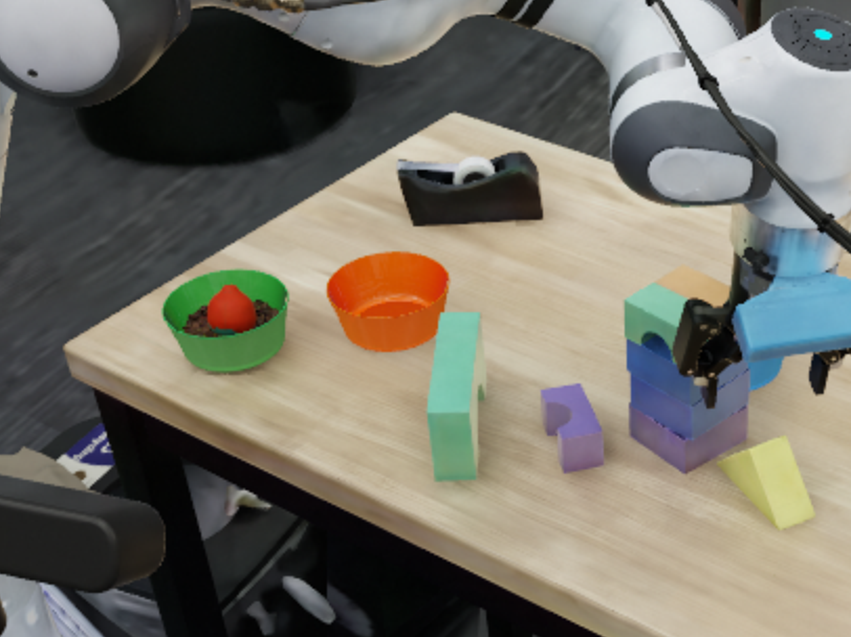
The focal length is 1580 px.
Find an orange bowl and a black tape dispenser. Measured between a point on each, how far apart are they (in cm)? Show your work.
Orange bowl: at (361, 290), depth: about 158.5 cm
Black tape dispenser: at (514, 185), depth: about 169.3 cm
Gap in the image plane: about 18.9 cm
Depth gap = 169.3 - 158.5 = 10.8 cm
Total distance = sqrt(gap in the image plane^2 + depth gap^2) = sqrt(18.9^2 + 10.8^2) = 21.8 cm
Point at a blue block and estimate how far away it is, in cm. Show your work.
Pixel: (699, 413)
Opposite edges: (633, 407), (747, 403)
Size in pixels = sqrt((747 - 633)^2 + (407 - 403)^2) = 114 px
Physical size: about 10.1 cm
Distance from the camera = focal length * physical size / size in pixels = 1580 * 10.1 / 114 = 140.0 cm
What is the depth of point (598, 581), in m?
1.28
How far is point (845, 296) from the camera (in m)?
1.12
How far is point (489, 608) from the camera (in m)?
1.41
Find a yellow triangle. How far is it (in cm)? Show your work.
Pixel: (780, 489)
Opposite edges: (751, 448), (783, 529)
Size in pixels = sqrt((783 - 751)^2 + (529 - 448)^2) = 87 px
Physical size: about 7.3 cm
Distance from the camera = focal length * physical size / size in pixels = 1580 * 7.3 / 87 = 132.6 cm
